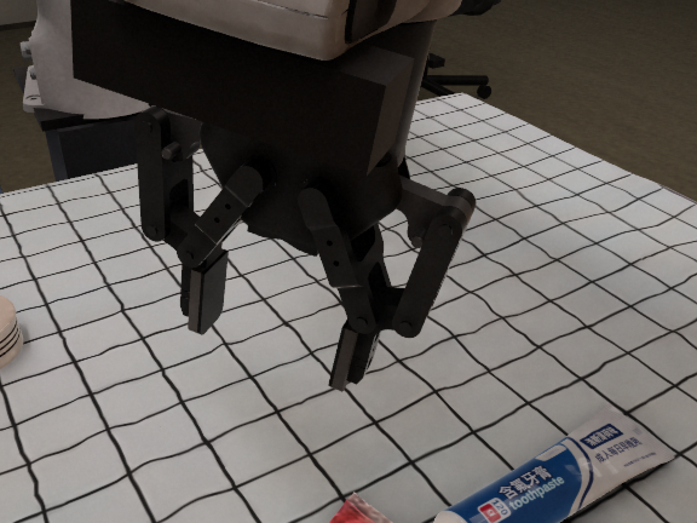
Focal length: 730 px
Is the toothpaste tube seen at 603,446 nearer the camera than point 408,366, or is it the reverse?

The toothpaste tube seen at 603,446 is nearer.

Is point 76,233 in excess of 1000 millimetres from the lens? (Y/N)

N

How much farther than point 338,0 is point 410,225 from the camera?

Point 410,225 is farther by 113 millimetres.

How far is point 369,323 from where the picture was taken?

About 297 millimetres from the camera.

